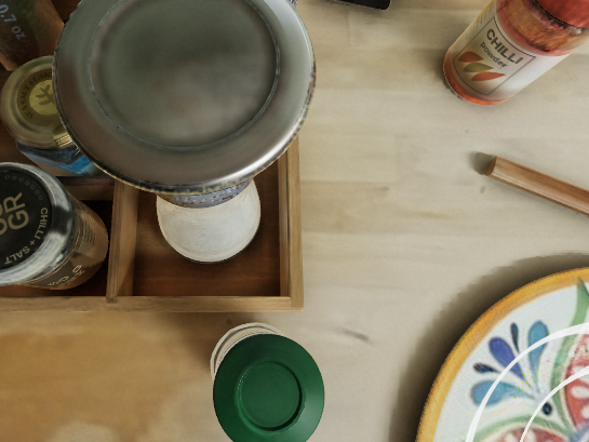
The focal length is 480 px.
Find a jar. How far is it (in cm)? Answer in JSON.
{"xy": [517, 50], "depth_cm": 27.1}
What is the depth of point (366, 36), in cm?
34.5
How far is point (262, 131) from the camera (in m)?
0.111
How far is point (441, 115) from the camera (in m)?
0.330
